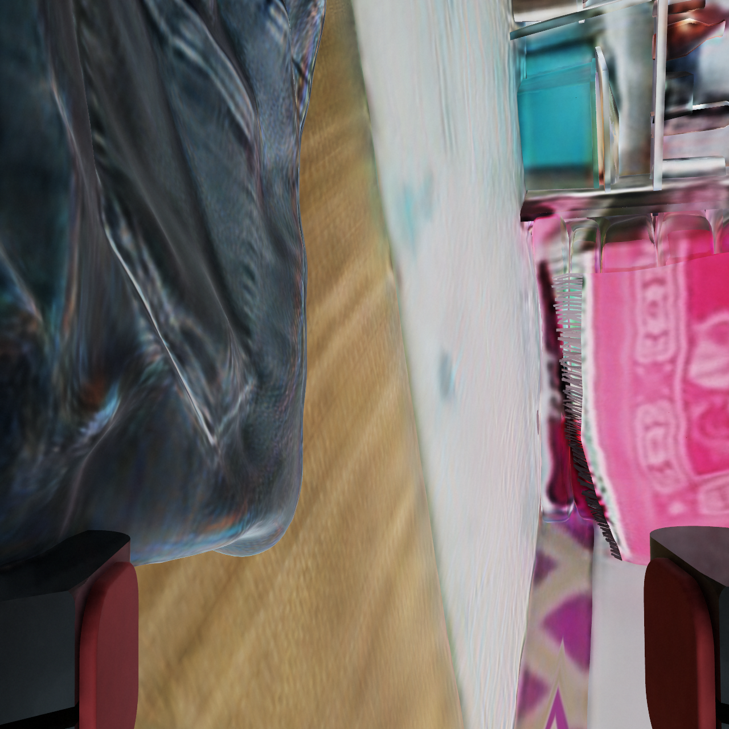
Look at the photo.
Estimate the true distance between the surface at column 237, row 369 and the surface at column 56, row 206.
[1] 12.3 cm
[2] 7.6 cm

[1]

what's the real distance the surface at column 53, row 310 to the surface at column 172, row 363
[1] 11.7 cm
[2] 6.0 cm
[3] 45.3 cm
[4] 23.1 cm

[2]

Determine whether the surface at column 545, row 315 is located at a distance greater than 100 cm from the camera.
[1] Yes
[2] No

[1]

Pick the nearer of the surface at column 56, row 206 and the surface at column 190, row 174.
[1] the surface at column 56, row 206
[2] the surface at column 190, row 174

[1]

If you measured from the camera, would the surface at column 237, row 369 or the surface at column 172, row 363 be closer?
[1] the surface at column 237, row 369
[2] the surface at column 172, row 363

[2]

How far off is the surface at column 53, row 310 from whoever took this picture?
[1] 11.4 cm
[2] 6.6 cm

[1]

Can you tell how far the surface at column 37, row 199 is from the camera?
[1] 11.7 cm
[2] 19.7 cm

[1]

